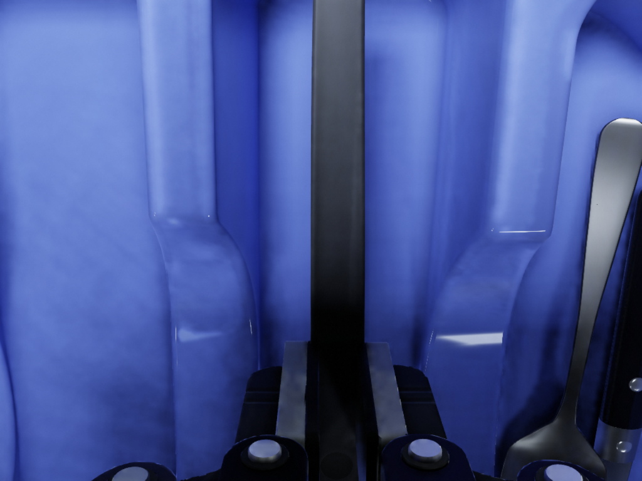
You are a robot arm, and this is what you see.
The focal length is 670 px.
**Question:** Please tell me the depth of the spot at [82, 367] as seen from the camera. Use centimetres.
**Answer:** Close to 18.9 cm.

**Question:** What depth does the camera see the steel teaspoon at [612, 207] at in centimetres?
**Answer:** Maybe 17.0 cm.

**Question:** depth from camera for the spot at [439, 196]
Use centimetres.
**Answer:** It's 16.7 cm away.

**Question:** Kindly provide the distance between the spot at [418, 200] and the spot at [47, 112]. Use centimetres.
**Answer:** Looks like 9.8 cm.

**Question:** The spot at [409, 374] — depth in centimetres?
**Answer:** The camera is 13.0 cm from the spot at [409, 374].

**Question:** Check whether the distance from the camera to the spot at [47, 112] exceeds 40 cm.
**Answer:** no

